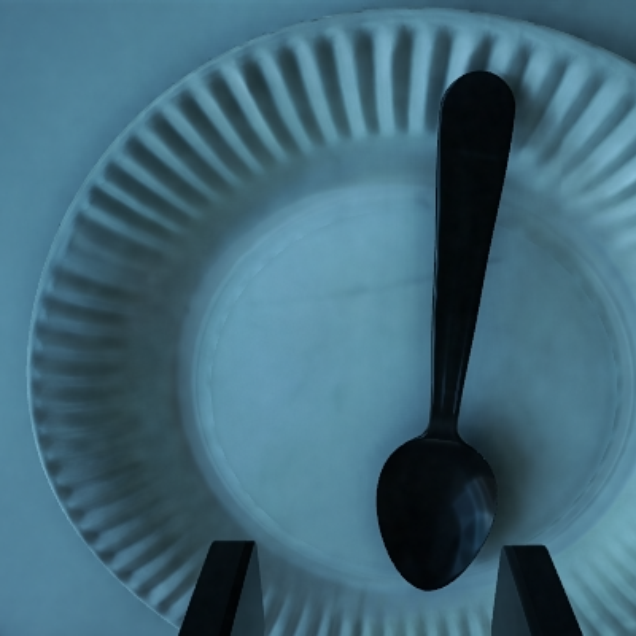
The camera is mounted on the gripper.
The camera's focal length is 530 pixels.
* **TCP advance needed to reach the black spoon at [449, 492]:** 3.0 in
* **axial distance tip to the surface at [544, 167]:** 3.0 in
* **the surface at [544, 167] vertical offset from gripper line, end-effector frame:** up: 2.4 in
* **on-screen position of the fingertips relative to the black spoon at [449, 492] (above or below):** below
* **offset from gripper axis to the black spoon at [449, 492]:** right: 1.0 in, down: 1.7 in
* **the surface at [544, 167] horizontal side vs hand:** right
